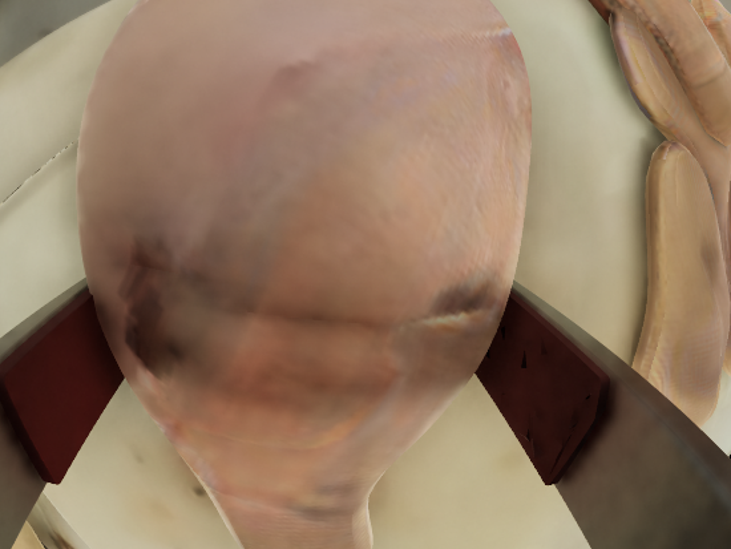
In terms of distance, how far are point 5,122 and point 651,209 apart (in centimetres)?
20.7

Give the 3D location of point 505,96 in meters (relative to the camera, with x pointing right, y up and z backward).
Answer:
(0.026, 0.032, -0.058)

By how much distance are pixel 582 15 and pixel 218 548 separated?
21.5 centimetres

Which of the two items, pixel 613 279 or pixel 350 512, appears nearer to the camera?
pixel 350 512

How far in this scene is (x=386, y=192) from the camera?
41 millimetres

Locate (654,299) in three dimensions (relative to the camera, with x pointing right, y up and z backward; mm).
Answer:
(97, -6, -97)

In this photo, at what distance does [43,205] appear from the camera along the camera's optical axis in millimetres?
70

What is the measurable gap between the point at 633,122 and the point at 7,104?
204 millimetres

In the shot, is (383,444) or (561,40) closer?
(383,444)

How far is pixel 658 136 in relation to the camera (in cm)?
9.8

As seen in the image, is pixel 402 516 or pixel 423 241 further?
pixel 402 516

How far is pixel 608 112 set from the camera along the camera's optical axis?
9.3 cm

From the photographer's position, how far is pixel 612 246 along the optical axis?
9.9cm

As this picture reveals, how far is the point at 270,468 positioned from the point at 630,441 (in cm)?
5.9

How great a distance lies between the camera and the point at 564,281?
0.097m

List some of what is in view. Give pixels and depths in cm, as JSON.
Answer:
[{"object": "raw chicken", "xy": [683, 329], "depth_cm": 8.8}]

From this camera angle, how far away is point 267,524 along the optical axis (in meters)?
0.065

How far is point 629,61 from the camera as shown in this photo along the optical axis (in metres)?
0.084
